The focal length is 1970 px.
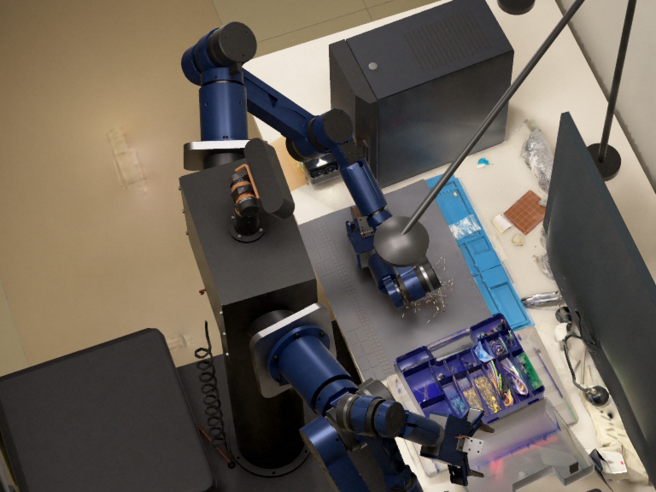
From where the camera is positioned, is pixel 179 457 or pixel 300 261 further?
pixel 179 457

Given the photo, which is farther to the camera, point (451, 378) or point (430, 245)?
point (430, 245)

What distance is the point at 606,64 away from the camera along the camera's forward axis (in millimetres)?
4463

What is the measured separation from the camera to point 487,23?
13.519 feet

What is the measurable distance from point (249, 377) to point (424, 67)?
0.73 meters

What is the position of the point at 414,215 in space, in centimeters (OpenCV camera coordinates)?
(14.9, -5.2, 340.1)

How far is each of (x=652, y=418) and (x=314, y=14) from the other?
2.09m

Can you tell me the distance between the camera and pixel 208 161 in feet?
12.52

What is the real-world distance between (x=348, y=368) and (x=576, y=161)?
0.98 meters

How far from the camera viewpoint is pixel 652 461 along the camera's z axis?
3900 mm

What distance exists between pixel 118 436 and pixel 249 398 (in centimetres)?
42.3

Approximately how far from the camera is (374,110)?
405.9 cm

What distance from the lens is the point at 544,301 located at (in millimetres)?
4181

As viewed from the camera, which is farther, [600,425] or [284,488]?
[284,488]

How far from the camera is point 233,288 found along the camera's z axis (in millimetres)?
3597

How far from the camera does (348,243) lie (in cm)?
421.7

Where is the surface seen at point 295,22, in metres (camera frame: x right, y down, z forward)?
(-0.092, -0.627, 5.546)
